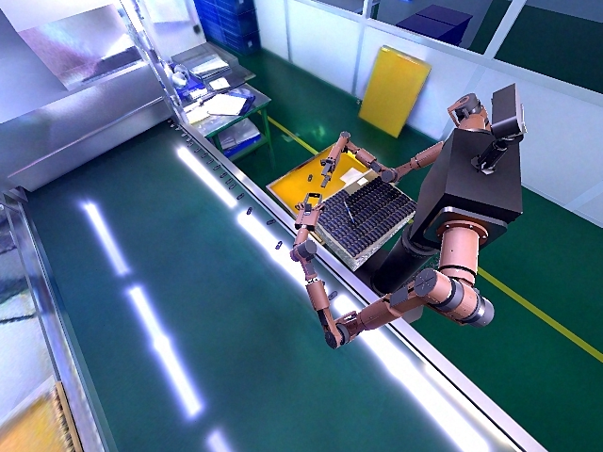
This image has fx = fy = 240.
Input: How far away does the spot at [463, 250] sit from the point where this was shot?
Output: 596mm
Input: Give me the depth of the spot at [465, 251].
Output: 592mm
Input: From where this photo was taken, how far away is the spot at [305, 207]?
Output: 989mm
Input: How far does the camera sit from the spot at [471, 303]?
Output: 535mm
